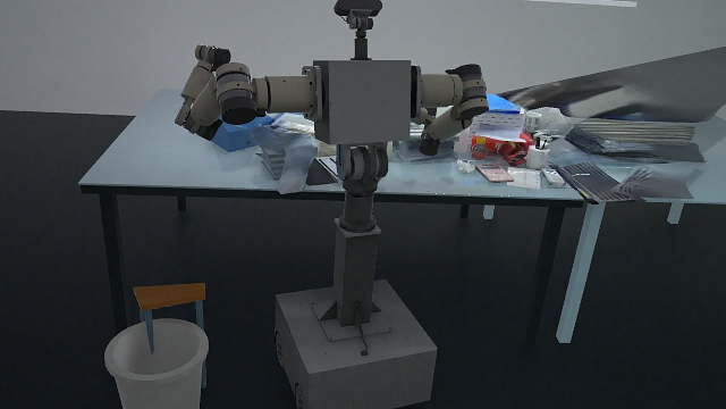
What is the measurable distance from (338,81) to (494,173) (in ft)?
3.149

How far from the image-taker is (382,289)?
255.2 centimetres

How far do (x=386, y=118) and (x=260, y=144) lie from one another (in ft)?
2.346

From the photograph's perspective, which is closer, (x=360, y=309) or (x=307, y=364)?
(x=307, y=364)

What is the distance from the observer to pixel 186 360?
2212 millimetres

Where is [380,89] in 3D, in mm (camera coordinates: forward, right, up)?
(1951, 57, 375)

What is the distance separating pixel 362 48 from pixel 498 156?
1.092 m

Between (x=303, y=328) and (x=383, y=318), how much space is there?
1.040 ft

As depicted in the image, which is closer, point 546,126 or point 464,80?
point 464,80

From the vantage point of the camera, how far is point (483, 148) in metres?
2.738

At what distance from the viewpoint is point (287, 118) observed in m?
2.832

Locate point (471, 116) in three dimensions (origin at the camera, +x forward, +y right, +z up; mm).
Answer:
(2199, 397, 322)

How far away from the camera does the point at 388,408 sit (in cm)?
223.7

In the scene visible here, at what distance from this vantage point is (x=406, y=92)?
1.986m

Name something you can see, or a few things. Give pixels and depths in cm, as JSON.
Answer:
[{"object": "wooden seat", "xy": [162, 298], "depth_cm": 215.5}, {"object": "off-white bucket", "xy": [174, 345], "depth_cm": 220.6}]

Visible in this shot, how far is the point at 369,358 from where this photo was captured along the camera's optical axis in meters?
2.129

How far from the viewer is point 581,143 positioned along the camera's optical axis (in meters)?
2.915

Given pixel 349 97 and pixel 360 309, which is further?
pixel 360 309
